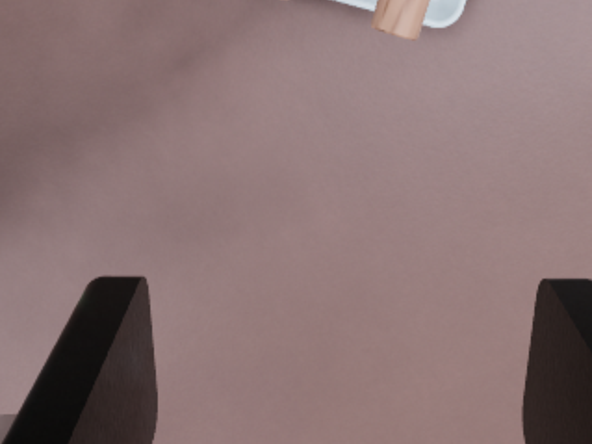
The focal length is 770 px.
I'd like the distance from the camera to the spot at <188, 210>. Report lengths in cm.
38 centimetres
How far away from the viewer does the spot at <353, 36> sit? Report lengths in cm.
35 centimetres
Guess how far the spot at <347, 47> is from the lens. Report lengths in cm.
36 centimetres
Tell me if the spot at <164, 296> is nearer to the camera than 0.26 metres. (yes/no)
no
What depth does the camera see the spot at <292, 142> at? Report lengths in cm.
37 centimetres
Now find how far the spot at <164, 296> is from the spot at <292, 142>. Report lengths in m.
0.11 metres
